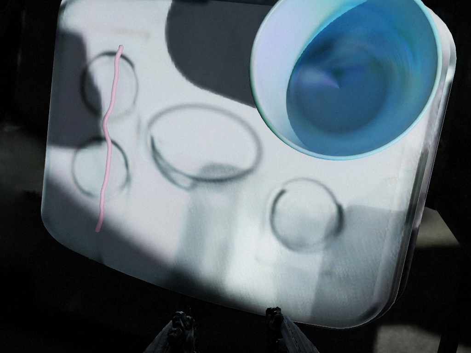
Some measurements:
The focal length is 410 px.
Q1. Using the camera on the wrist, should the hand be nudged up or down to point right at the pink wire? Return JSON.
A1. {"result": "up"}

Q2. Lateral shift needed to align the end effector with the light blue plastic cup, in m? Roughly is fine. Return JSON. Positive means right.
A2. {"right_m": 0.06}

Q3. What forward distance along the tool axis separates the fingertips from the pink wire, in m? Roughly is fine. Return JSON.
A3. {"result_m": 0.21}

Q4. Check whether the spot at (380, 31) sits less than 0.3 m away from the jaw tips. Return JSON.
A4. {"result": true}

